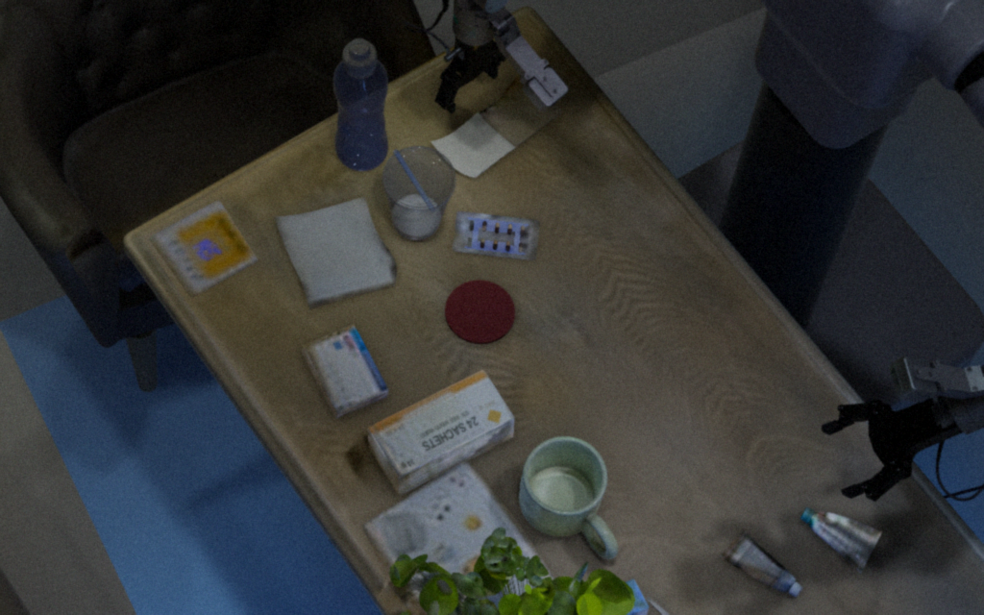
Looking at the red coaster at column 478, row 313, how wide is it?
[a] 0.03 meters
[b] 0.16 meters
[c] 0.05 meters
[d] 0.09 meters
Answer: d
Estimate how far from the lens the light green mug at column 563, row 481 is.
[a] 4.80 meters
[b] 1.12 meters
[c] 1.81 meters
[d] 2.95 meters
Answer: d
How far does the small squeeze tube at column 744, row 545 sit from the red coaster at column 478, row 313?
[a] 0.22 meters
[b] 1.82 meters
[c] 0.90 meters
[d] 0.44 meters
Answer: d
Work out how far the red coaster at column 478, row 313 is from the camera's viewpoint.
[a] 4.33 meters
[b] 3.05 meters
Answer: b
